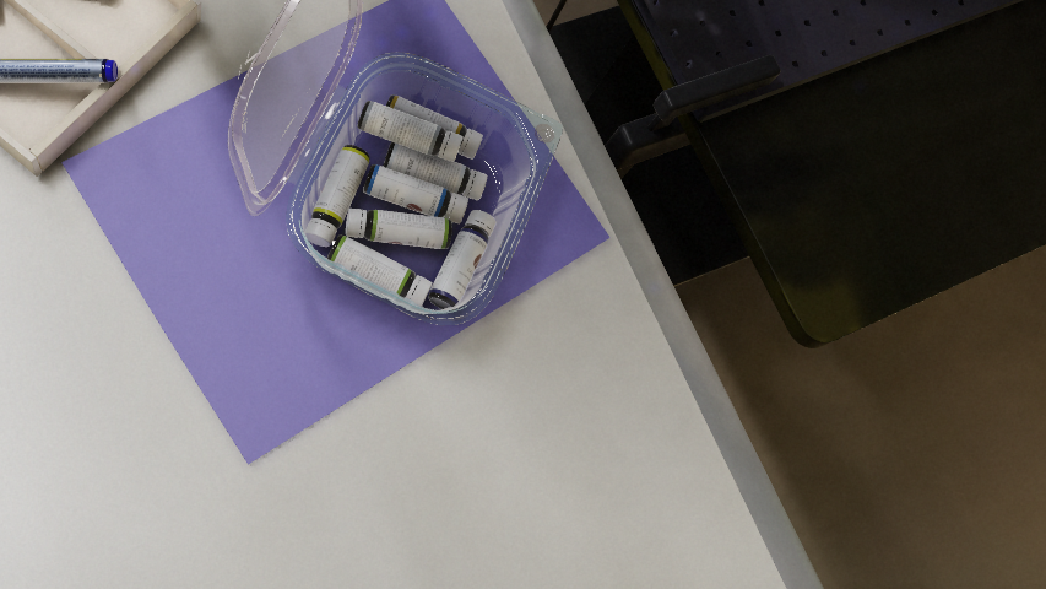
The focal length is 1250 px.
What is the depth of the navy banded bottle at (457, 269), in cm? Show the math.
Real size ≈ 6.7 cm
Opposite edges: (439, 307), (479, 227)
Size in the image = sqrt((479 - 439)^2 + (307 - 227)^2) = 89 px
Distance from the camera = focal length * real size / size in the image = 1250 * 6.7 / 89 = 94.1 cm
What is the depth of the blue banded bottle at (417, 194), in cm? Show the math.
Real size ≈ 6.5 cm
Opposite edges: (366, 177), (448, 205)
Size in the image = sqrt((448 - 366)^2 + (205 - 177)^2) = 87 px
Distance from the camera = focal length * real size / size in the image = 1250 * 6.5 / 87 = 93.4 cm
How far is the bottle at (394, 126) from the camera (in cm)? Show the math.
Real size ≈ 6.4 cm
Opposite edges: (361, 114), (442, 143)
Size in the image = sqrt((442 - 361)^2 + (143 - 114)^2) = 86 px
Distance from the camera = focal length * real size / size in the image = 1250 * 6.4 / 86 = 93.0 cm
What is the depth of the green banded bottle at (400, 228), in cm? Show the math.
Real size ≈ 6.4 cm
Opposite edges: (365, 224), (451, 234)
Size in the image = sqrt((451 - 365)^2 + (234 - 224)^2) = 87 px
Distance from the camera = focal length * real size / size in the image = 1250 * 6.4 / 87 = 92.0 cm
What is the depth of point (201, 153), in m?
0.945
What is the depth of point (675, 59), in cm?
100.7
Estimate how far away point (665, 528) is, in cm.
90.8
